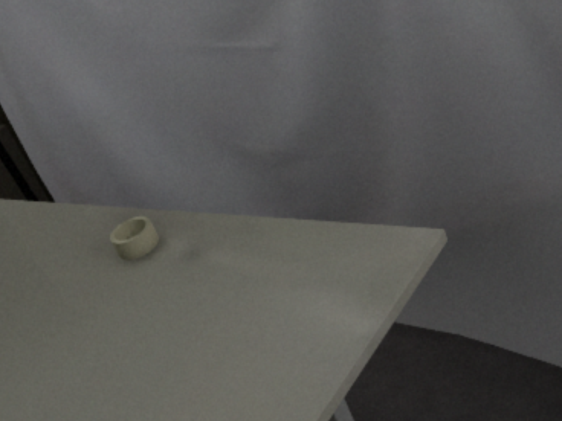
Query: I want the one farther from the camera, the spot at (113, 374) or the spot at (106, 272).
Result: The spot at (106, 272)
Query: The spot at (34, 301) vs the spot at (361, 267), which is nearer the lens?
Result: The spot at (361, 267)
Query: Range to the spot at (170, 278), in m?
Result: About 1.91 m
Query: Does the spot at (211, 220) appear closer to the camera than the spot at (164, 412) in this picture? True or false?
Result: False
Query: Find the real distance, not the image one, between the spot at (361, 267) and the spot at (113, 374). [m]
Result: About 0.47 m
Query: Calculate the distance from the spot at (34, 301) to the spot at (211, 220). [m]
Result: About 0.41 m
